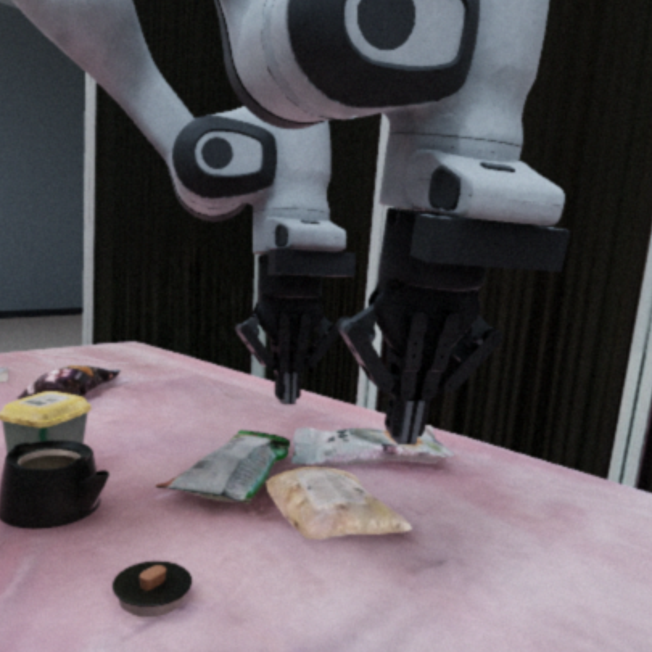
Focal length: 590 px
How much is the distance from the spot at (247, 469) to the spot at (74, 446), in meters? 0.184
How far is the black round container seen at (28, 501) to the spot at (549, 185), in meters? 0.507
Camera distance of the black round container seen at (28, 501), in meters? 0.534
